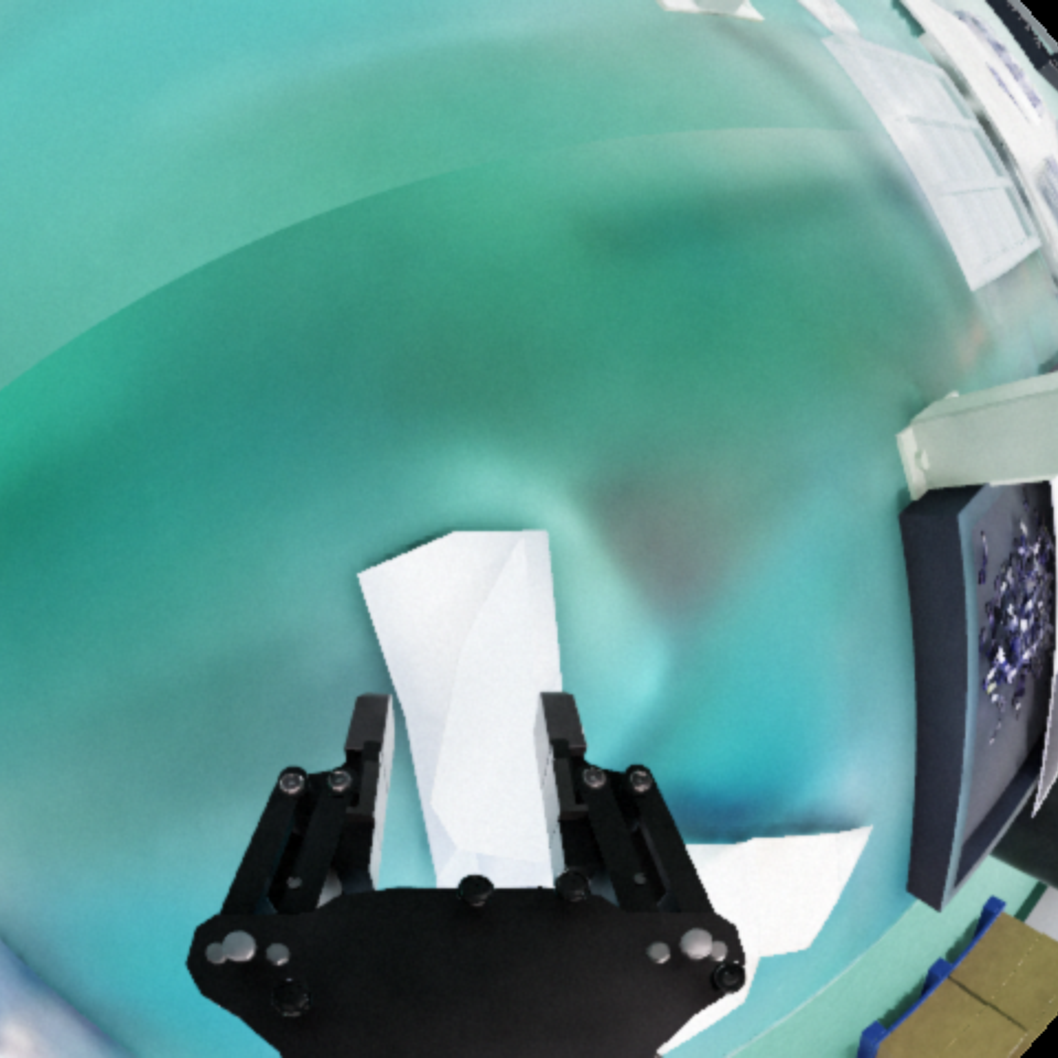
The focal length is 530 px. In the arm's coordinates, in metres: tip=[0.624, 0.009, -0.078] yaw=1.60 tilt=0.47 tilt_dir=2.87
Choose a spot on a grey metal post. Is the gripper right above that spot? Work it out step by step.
Grey metal post: pixel (1001, 441)
Going straight down, the gripper lands at: (456, 697)
Offset right in the image ≈ 0.247 m
Offset up in the image ≈ 0.086 m
Image right, in the arm's axes = (cos(yaw), sin(yaw)) = (cos(1.60), sin(1.60)) = (-0.029, 1.000)
Image up, in the arm's axes = (-sin(yaw), cos(yaw)) = (-1.000, -0.029)
Move = offset right × image right + offset up × image up = 0.247 × (-0.029, 1.000) + 0.086 × (-1.000, -0.029) = (-0.093, 0.245) m
Target = tip + move = (0.624, 0.009) + (-0.093, 0.245) = (0.531, 0.254) m
Distance to move = √((-0.093)² + 0.245²) = 0.262 m
Lined up (within 0.02 m)? 0.262 ≥ 0.02, so no
